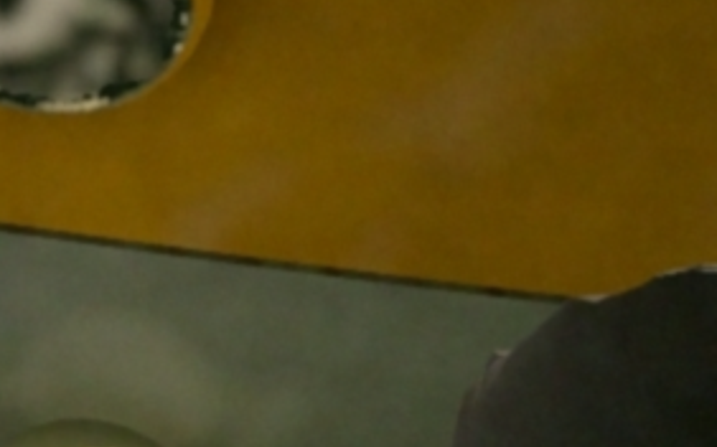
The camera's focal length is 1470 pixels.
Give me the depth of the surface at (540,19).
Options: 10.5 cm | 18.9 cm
10.5 cm
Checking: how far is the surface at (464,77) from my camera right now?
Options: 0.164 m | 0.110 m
0.110 m
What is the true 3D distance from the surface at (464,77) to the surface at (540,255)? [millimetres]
23 mm
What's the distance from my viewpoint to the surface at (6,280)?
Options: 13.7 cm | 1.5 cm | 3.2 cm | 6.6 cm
13.7 cm
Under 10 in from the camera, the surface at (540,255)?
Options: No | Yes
Yes
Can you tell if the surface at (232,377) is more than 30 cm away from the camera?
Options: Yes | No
No
